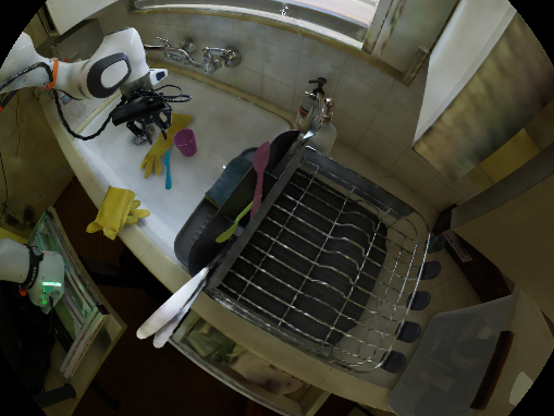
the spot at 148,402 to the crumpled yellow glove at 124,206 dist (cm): 153
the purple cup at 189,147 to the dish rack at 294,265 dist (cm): 53
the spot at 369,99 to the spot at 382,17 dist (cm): 19
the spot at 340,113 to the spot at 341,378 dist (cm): 62
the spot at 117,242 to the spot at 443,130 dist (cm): 177
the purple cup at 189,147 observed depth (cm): 66
